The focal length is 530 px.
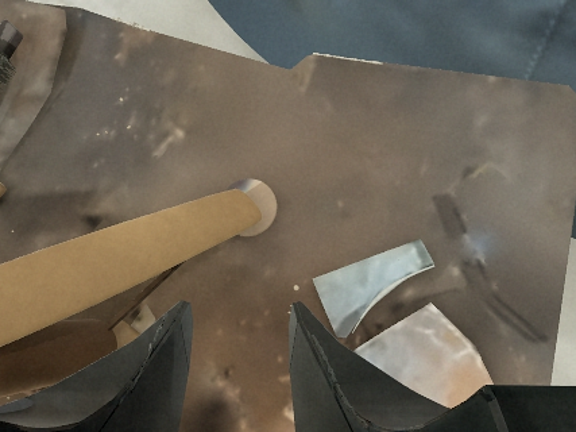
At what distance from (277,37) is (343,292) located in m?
0.520

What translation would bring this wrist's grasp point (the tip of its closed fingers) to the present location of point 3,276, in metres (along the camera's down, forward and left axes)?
(0.004, 0.078, 0.107)

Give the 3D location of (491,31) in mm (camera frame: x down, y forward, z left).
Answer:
(-174, 497, -192)

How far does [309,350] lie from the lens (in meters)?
0.106

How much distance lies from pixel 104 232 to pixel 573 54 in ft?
1.364

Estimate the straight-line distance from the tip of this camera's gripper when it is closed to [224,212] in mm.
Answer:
200

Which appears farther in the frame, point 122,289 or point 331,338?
point 122,289

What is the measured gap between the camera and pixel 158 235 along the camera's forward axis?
0.946 ft

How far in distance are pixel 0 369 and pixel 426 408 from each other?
22.1 centimetres

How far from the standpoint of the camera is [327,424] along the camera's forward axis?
0.087 m

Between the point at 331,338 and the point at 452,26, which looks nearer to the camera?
the point at 331,338

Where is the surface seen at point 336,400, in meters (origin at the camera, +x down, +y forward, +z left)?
(0.028, 0.080, -0.007)

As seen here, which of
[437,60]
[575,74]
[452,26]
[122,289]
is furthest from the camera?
[437,60]

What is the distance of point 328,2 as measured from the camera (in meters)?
0.672

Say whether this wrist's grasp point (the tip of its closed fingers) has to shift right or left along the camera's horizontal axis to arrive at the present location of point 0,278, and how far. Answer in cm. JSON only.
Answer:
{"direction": "left", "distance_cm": 10.7}

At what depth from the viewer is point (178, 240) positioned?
11.62 inches

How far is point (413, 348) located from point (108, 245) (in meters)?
0.202

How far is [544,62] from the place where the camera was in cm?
48.5

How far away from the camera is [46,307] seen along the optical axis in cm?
22.2

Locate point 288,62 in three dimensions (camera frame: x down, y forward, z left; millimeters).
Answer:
(-226, 774, 0)

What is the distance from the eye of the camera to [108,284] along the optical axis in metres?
0.249

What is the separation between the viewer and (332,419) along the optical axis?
83 mm

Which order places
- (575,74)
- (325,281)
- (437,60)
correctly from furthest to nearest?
1. (437,60)
2. (575,74)
3. (325,281)

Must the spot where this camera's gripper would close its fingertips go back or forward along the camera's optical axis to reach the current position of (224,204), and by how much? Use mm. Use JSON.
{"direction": "forward", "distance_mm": 202}

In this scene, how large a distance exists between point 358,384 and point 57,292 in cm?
18.2

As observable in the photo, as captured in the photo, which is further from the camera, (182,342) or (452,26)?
(452,26)

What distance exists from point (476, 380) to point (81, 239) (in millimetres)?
253
